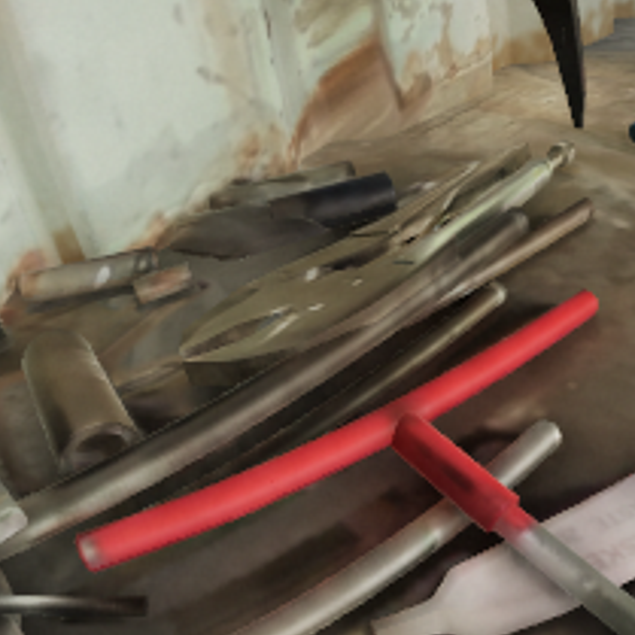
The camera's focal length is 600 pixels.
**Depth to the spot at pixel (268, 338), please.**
About 0.21 m.

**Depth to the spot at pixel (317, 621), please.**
About 0.14 m.

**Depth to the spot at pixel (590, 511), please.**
About 0.15 m.

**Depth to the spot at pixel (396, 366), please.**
About 0.21 m.

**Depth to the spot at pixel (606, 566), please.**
About 0.14 m.

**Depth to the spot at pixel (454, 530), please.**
About 0.16 m.

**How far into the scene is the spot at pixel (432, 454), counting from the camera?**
About 0.16 m.

